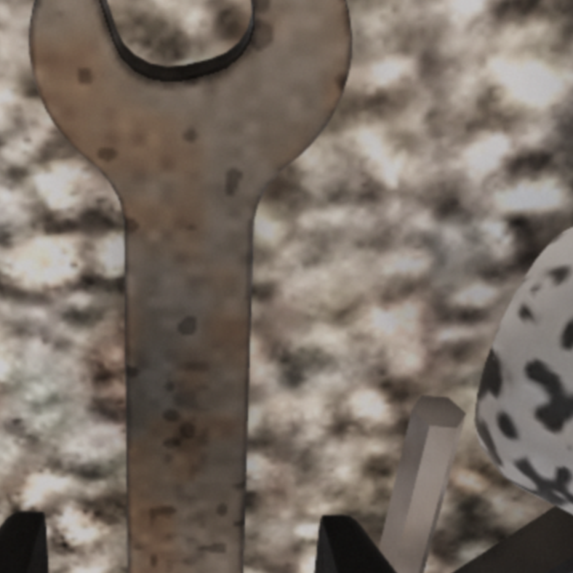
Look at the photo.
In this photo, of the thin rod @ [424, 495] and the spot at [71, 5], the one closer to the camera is the spot at [71, 5].
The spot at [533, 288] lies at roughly 98 millimetres from the camera.
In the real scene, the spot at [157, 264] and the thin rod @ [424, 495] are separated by 39 millimetres, point to point.
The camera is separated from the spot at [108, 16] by 93 millimetres.
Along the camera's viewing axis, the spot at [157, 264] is 105 millimetres out.
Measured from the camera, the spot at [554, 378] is 95 millimetres away.
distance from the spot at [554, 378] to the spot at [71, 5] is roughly 49 millimetres
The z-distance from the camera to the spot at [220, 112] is 97 millimetres.
